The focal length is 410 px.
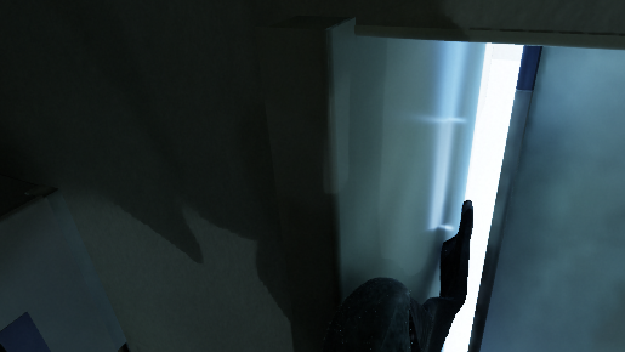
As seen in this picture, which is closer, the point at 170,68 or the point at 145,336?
the point at 170,68

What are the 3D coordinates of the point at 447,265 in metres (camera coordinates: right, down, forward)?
(0.117, 0.077, 0.353)

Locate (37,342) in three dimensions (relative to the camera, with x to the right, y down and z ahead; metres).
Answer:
(-0.144, 0.088, 0.227)

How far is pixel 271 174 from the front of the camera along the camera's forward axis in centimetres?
14.8

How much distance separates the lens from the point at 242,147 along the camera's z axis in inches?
5.82

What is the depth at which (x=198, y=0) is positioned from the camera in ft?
0.414

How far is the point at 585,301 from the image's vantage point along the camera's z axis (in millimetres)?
515

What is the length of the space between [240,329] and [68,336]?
109mm

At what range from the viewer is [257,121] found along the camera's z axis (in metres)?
0.139

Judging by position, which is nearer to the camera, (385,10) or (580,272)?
(385,10)

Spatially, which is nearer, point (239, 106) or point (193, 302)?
point (239, 106)

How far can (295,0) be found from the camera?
11.2 centimetres

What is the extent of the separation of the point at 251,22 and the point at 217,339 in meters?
0.171

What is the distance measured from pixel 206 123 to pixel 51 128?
96 millimetres

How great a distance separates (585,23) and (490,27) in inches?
0.74

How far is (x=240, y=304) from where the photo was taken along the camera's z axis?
199mm

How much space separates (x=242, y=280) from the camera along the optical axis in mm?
189
